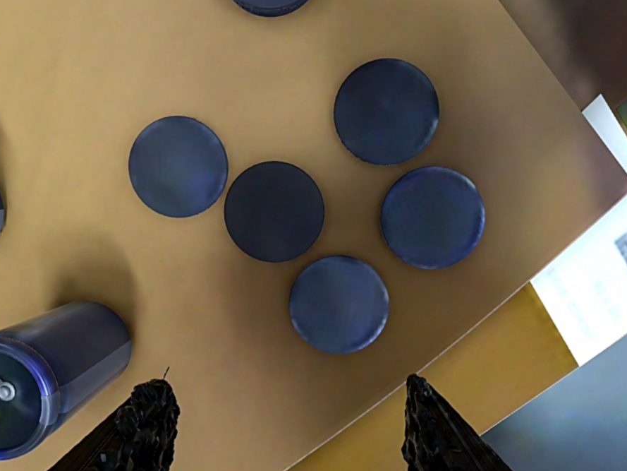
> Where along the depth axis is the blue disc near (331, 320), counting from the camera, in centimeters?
16.2 centimeters.
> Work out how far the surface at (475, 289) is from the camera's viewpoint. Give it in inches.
6.4 inches.
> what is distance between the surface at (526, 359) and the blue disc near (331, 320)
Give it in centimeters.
8.9 centimeters.
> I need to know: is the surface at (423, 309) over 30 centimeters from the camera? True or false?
False.
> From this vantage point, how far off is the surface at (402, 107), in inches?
6.1 inches.
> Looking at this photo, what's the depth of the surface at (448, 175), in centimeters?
15.6 centimeters.
